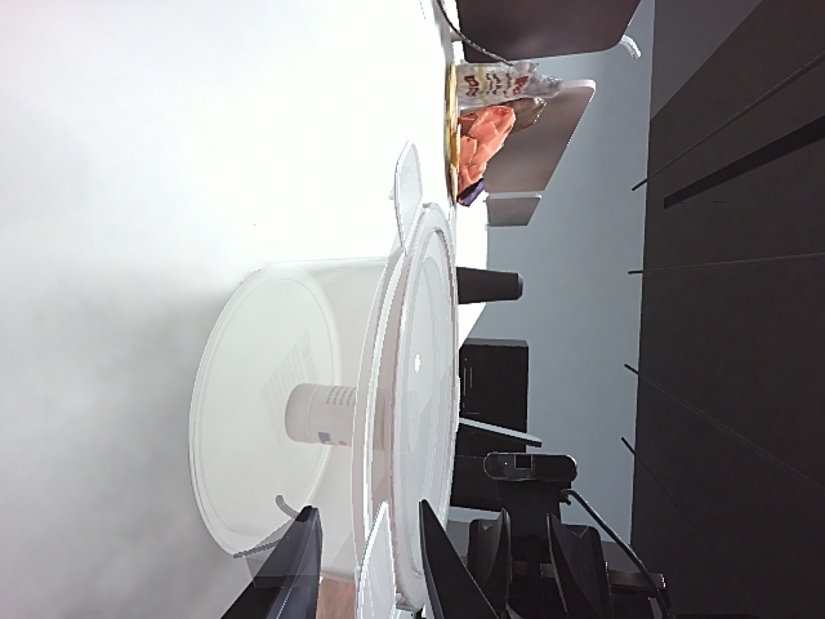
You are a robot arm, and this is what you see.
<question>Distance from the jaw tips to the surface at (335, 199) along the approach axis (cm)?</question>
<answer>around 21.2cm</answer>
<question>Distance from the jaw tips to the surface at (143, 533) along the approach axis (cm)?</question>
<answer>around 2.6cm</answer>
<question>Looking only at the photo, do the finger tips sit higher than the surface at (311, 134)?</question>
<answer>no</answer>
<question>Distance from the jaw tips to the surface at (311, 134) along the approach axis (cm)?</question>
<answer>around 18.5cm</answer>
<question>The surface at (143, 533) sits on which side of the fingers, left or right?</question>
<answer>left</answer>
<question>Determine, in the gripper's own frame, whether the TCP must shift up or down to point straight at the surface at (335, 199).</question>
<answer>up</answer>
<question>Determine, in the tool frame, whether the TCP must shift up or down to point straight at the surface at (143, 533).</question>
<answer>down</answer>
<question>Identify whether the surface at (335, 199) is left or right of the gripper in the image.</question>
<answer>left</answer>
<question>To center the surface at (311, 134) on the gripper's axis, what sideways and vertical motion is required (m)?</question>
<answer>left by 0.041m and up by 0.100m</answer>
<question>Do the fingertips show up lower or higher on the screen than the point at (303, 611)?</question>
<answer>higher</answer>
